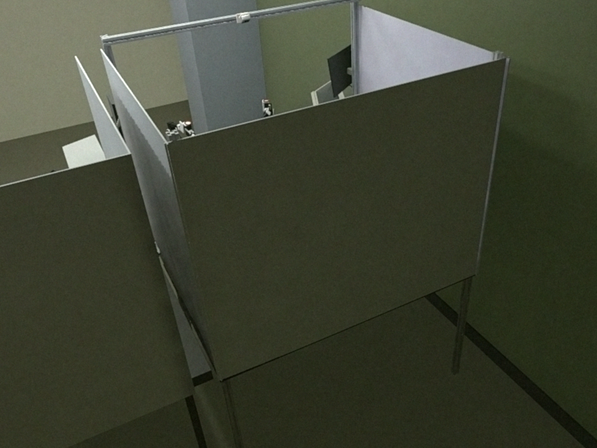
The surface at 291,346 has a depth from the camera of 7 ft.
From the camera's viewpoint, the farther of the surface at 295,331 and the surface at 269,108 is the surface at 269,108.
In this image, the depth of the surface at 158,137 is roughly 5 ft.
For the surface at 478,256 versus the surface at 409,165, closer to the camera is the surface at 409,165.
